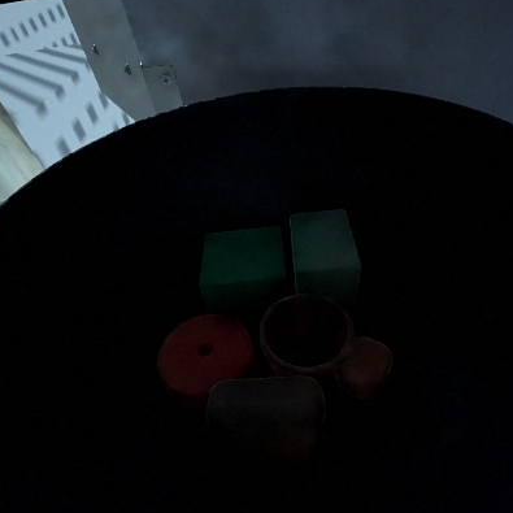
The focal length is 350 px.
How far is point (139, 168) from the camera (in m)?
0.154
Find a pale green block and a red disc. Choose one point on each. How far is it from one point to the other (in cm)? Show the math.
Pale green block: pixel (327, 243), depth ~ 12.6 cm
Red disc: pixel (185, 364), depth ~ 12.2 cm
Offset across the image ~ 6.7 cm
Depth offset = 12.6 - 12.2 = 0.4 cm
Total distance = sqrt(offset across the image**2 + depth offset**2) = sqrt(6.7**2 + 0.4**2) = 6.7 cm
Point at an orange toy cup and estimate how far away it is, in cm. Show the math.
Pixel: (361, 361)
Edges: (260, 323), (390, 366)
Span in the image = sqrt((390 - 260)**2 + (366 - 323)**2) = 137 px
Physical span ~ 4.2 cm
Depth = focal length * physical span / span in the image = 350 * 4.2 / 137 = 10.7 cm
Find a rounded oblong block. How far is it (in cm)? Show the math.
Pixel: (287, 414)
Edges: (208, 422), (324, 418)
Span in the image = sqrt((324 - 208)**2 + (422 - 418)**2) = 116 px
Physical span ~ 3.2 cm
Depth = focal length * physical span / span in the image = 350 * 3.2 / 116 = 9.7 cm
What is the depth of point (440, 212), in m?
0.136
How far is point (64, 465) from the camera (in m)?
0.085
